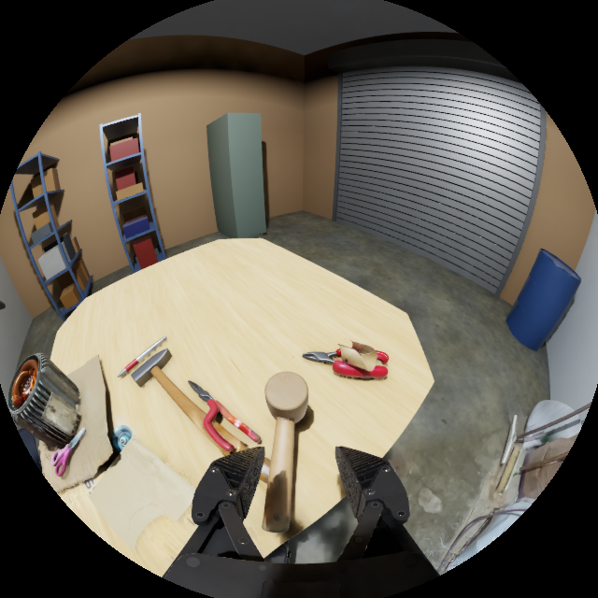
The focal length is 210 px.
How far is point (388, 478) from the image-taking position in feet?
0.278

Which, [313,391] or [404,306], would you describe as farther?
[404,306]

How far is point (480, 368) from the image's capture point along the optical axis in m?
1.150

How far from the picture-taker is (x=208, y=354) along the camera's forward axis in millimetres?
388

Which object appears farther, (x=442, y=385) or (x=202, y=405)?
(x=442, y=385)

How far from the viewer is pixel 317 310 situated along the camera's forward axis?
1.626 feet

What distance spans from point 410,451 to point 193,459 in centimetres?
107.9

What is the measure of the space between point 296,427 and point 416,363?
0.259m

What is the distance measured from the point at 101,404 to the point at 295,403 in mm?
373

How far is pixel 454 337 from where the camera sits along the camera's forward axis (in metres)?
1.416

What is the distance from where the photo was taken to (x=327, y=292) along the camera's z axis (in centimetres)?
55.1

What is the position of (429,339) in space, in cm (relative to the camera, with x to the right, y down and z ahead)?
(100.2, 31.3, 141.7)

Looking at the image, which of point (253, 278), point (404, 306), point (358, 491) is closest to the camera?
point (358, 491)

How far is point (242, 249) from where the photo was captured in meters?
0.778

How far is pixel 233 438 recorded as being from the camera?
0.245 metres

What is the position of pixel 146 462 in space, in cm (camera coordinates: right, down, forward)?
(-23.6, 25.3, 20.0)

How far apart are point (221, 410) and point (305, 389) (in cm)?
14.7
